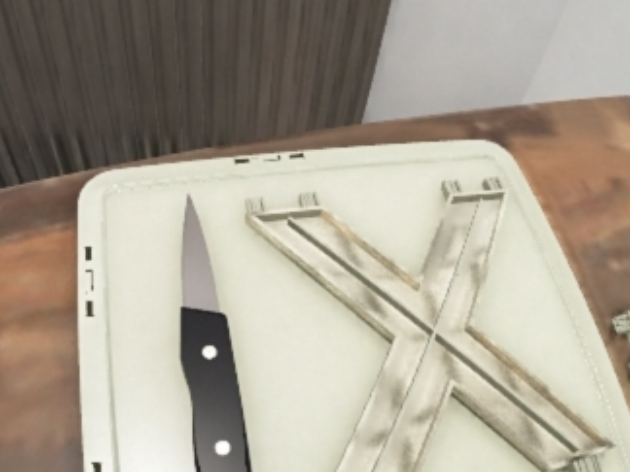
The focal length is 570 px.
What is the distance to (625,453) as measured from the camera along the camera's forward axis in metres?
0.237

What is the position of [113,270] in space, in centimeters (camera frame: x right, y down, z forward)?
(-9.4, 1.6, 25.7)

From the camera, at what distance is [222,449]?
205mm

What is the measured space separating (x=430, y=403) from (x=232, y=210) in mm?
135

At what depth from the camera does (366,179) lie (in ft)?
1.024

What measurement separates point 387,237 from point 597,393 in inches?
5.31

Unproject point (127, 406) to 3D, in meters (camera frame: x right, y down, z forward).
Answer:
(-0.077, 0.072, 0.221)

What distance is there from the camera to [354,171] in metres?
0.314

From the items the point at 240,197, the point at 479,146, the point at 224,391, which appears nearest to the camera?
the point at 224,391

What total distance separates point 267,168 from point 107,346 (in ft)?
0.418

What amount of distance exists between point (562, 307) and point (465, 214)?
0.072 meters

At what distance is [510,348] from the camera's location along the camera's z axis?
26.4 centimetres

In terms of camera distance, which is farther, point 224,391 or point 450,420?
point 450,420

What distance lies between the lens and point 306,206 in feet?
0.929

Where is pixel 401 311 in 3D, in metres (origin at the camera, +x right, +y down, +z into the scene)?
(0.040, 0.035, 0.261)

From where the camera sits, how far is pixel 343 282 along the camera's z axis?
0.875 ft

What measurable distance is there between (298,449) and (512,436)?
9.3cm

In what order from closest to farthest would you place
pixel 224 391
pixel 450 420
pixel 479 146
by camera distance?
pixel 224 391, pixel 450 420, pixel 479 146

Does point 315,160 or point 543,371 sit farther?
point 315,160

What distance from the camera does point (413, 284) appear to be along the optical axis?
10.58 inches

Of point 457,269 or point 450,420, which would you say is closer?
point 450,420

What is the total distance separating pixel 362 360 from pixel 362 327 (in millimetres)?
16

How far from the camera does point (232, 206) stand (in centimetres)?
28.8
